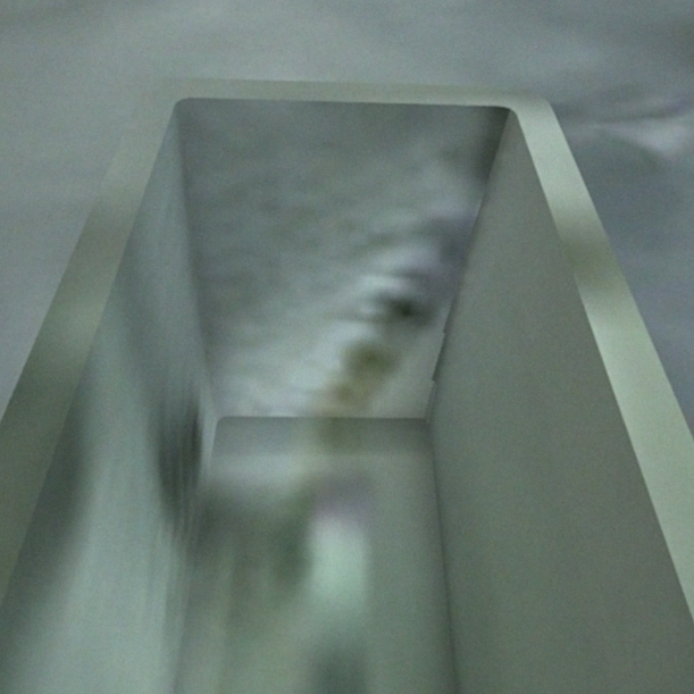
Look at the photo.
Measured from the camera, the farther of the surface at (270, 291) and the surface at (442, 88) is the surface at (270, 291).
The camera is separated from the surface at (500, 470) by 9 cm.
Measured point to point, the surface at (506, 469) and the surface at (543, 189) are 4 cm apart.
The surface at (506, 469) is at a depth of 9 cm.
